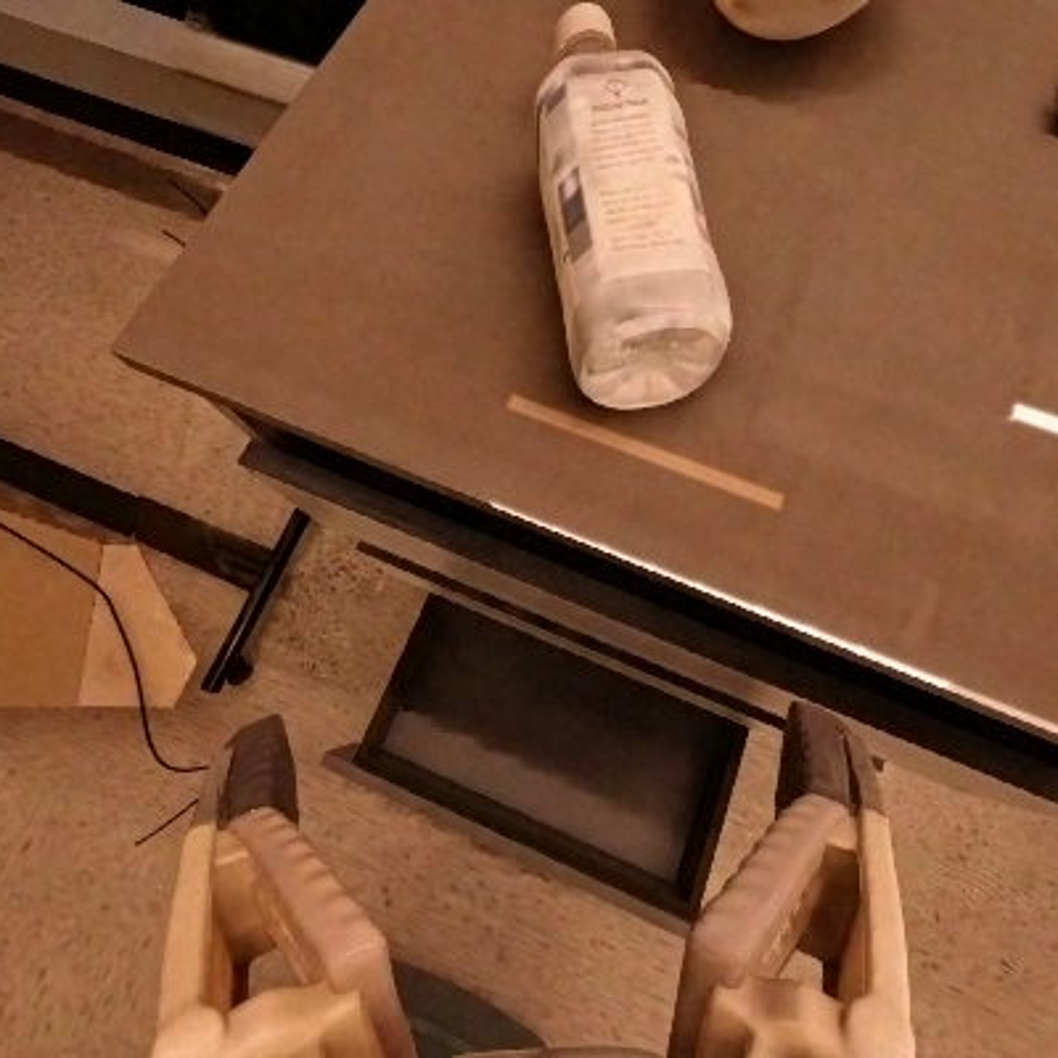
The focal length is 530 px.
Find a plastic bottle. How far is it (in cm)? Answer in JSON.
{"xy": [659, 255], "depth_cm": 19.2}
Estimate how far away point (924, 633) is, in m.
0.22
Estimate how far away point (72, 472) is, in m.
1.11
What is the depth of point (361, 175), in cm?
28.5
